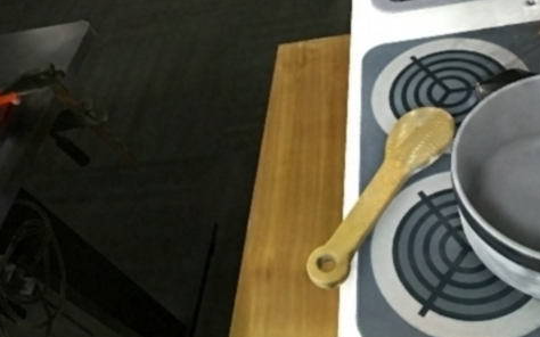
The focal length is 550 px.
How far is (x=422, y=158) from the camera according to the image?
1.202 feet

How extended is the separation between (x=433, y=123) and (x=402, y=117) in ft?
0.075

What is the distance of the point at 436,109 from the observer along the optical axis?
0.392 meters

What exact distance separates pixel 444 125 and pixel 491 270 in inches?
4.51

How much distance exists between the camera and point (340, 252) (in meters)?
0.345

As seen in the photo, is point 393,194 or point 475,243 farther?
point 393,194

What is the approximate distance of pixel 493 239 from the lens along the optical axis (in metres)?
0.269

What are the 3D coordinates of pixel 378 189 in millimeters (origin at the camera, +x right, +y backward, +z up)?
(73, -363, -14)

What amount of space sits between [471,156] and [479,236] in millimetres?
65

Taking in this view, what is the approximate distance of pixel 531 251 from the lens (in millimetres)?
255

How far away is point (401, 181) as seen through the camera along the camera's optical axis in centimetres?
36.3

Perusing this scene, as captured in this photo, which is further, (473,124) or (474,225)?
(473,124)

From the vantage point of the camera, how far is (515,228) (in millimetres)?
324

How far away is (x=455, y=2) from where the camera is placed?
459 mm

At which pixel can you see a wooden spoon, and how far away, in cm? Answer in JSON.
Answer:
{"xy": [430, 136], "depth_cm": 37.7}

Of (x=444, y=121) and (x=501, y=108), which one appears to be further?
(x=444, y=121)

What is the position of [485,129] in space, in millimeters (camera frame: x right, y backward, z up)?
(132, -329, 24)

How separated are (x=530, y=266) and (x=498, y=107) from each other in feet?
0.341
